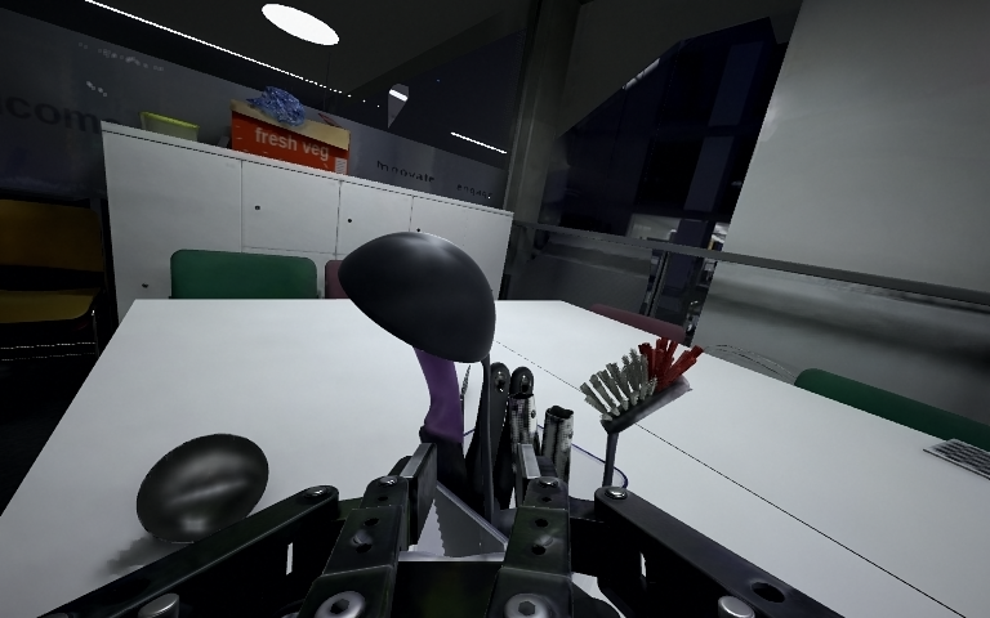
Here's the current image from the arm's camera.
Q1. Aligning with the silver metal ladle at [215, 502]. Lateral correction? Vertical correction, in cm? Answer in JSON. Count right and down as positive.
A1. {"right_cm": -26.0, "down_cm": 10.7}

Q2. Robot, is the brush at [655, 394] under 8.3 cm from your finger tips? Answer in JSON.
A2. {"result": false}

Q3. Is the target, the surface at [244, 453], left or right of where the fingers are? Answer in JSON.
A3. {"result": "left"}

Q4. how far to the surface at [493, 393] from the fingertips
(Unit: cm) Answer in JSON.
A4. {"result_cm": 10.4}

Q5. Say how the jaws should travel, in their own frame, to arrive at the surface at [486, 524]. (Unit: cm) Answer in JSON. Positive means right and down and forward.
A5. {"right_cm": 0.4, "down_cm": 4.0, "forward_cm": 3.2}

